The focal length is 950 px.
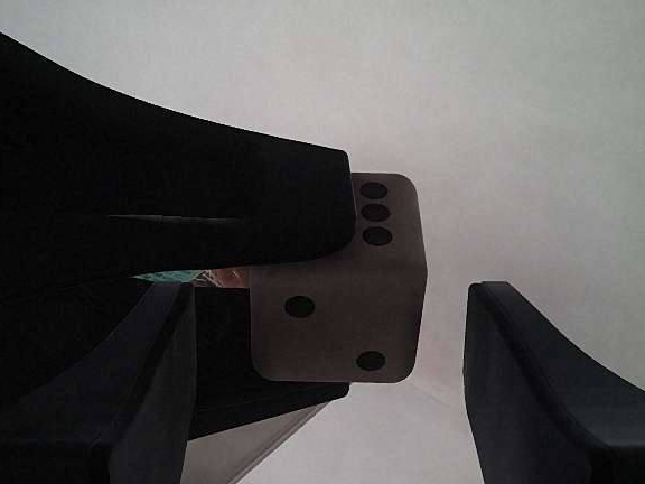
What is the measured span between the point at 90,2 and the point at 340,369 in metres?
0.35

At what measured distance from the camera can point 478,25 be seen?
0.998ft

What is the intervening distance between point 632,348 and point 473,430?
0.18m

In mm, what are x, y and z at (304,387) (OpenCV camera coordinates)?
(-3, 27, 174)

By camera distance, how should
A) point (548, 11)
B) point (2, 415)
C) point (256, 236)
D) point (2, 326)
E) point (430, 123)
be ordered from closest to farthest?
point (2, 415) < point (256, 236) < point (2, 326) < point (548, 11) < point (430, 123)

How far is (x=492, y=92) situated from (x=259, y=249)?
0.606 feet

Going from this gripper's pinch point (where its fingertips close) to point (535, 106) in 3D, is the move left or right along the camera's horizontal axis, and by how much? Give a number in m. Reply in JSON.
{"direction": "right", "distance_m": 0.067}

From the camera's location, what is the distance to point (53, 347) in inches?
7.09

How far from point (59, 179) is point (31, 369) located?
43 millimetres

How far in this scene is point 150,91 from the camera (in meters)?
0.47

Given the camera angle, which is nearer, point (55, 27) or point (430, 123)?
point (430, 123)

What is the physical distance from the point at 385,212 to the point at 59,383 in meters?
0.07

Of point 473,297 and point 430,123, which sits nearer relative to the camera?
point 473,297

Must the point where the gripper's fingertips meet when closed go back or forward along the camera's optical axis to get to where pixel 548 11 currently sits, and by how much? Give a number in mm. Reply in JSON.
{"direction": "forward", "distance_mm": 112}

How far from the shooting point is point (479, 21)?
0.30 metres

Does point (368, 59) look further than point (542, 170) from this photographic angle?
Yes

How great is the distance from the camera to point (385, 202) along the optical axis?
0.17 m

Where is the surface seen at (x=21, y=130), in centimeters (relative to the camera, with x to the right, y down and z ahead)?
(-5.1, -1.9, 16.1)

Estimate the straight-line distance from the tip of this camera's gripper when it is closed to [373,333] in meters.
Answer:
0.01

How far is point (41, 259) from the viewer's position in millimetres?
140

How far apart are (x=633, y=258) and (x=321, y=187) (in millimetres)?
182

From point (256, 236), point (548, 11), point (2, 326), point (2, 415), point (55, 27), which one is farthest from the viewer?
point (55, 27)

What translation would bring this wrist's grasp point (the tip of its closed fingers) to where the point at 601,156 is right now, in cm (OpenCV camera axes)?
(8.6, -4.5, 12.6)

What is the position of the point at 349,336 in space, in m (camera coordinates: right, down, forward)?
(0.005, 0.016, 0.164)

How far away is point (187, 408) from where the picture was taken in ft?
0.53

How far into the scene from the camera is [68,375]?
0.421ft

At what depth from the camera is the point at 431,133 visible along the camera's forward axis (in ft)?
1.13
